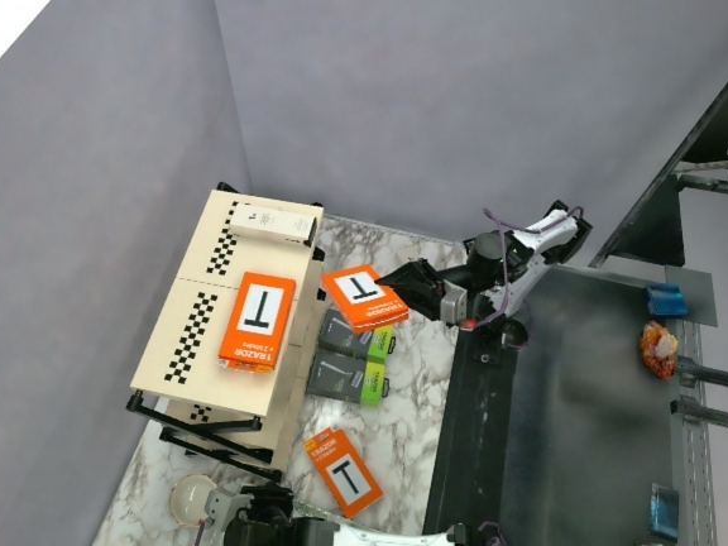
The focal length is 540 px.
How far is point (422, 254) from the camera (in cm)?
160.7
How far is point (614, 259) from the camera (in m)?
2.49
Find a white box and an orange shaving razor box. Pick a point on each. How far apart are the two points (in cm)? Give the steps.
White box: pixel (306, 225), depth ≈ 108.3 cm
Orange shaving razor box: pixel (354, 286), depth ≈ 99.6 cm
Difference in the image plane ≈ 15.1 cm
Depth difference = 108.3 - 99.6 = 8.7 cm
Distance = √(difference in the image plane² + depth difference²) = √(15.1² + 8.7²) = 17.4 cm
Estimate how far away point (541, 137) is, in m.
1.27
